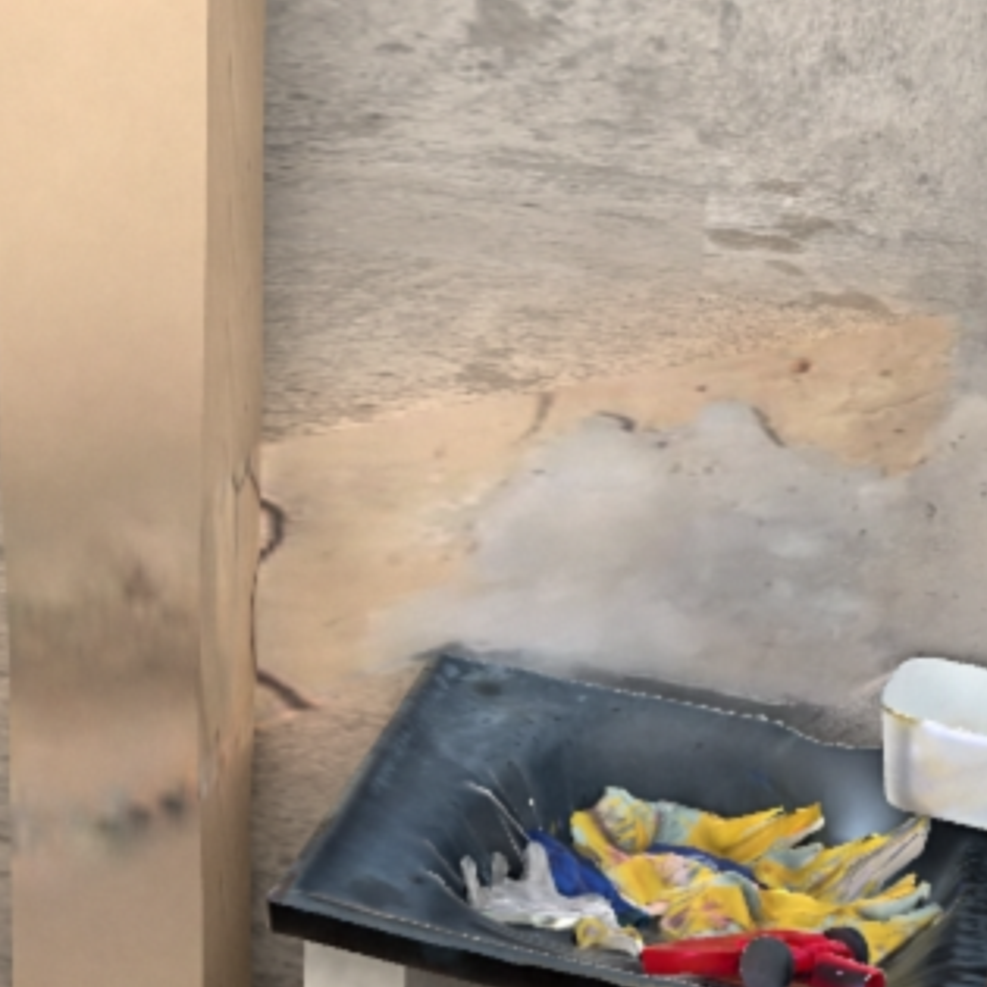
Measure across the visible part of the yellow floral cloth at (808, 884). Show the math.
Real size ≈ 31.9 cm
Edges: (592, 860), (927, 898)
Size in the image = sqrt((927 - 592)^2 + (898 - 860)^2) = 337 px
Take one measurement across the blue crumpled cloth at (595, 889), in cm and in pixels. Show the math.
Real size ≈ 11.4 cm
Edges: (548, 860), (651, 923)
Size in the image = sqrt((651 - 548)^2 + (923 - 860)^2) = 121 px
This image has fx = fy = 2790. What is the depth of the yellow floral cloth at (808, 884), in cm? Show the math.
Depth = focal length * real size / size in the image = 2790 * 31.9 / 337 = 264.1 cm
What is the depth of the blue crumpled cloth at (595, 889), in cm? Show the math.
Depth = focal length * real size / size in the image = 2790 * 11.4 / 121 = 262.9 cm
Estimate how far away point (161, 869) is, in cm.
290.1
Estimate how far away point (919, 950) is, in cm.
253.3
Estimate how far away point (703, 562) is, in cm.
276.8
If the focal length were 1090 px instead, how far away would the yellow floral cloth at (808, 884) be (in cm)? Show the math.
Depth = focal length * real size / size in the image = 1090 * 31.9 / 337 = 103.2 cm
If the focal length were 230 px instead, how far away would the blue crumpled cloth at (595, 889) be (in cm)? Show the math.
Depth = focal length * real size / size in the image = 230 * 11.4 / 121 = 21.7 cm
